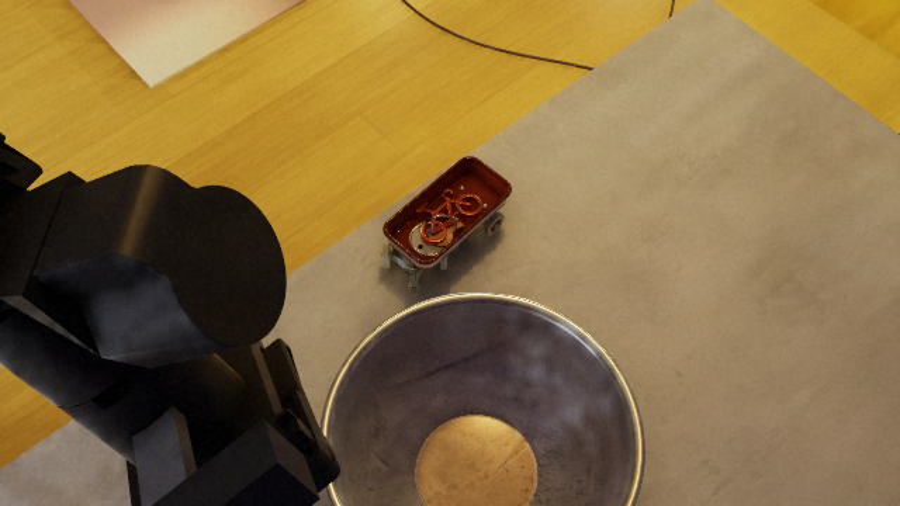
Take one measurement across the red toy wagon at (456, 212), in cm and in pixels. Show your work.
True span ≈ 10.5 cm
Edges: (397, 262), (501, 175)
Span in the image = sqrt((501 - 397)^2 + (262 - 175)^2) = 136 px
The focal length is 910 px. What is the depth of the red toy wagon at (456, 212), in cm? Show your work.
Distance from the camera = focal length * true span / span in the image = 910 * 10.5 / 136 = 70.3 cm
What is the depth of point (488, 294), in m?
0.607
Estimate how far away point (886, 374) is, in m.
0.667
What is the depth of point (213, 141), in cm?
173.6
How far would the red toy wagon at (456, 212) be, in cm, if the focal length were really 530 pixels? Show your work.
Distance from the camera = focal length * true span / span in the image = 530 * 10.5 / 136 = 40.9 cm
